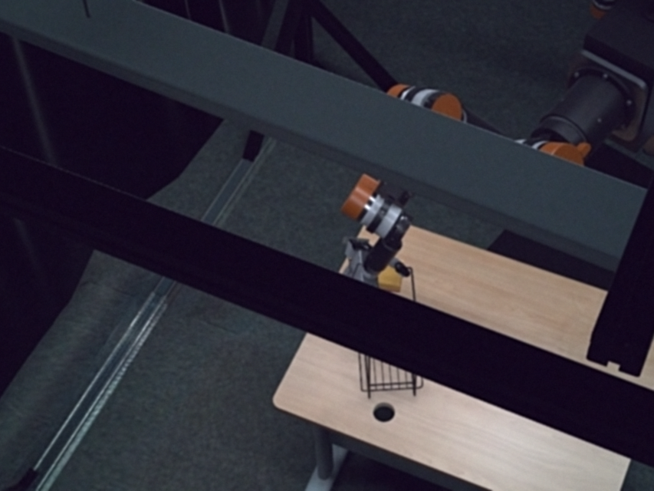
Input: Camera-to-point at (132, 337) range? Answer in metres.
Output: Estimated at 3.90 m.
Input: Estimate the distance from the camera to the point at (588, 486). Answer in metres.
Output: About 2.94 m.
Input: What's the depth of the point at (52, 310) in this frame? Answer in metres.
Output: It's roughly 3.96 m from the lens.
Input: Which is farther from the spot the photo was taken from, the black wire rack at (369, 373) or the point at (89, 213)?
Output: The black wire rack at (369, 373) is the more distant one.
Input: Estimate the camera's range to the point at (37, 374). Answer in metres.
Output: Close to 3.90 m.
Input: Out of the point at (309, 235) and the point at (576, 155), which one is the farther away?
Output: The point at (309, 235) is deeper.
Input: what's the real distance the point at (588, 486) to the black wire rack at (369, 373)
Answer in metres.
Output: They're about 0.54 m apart.
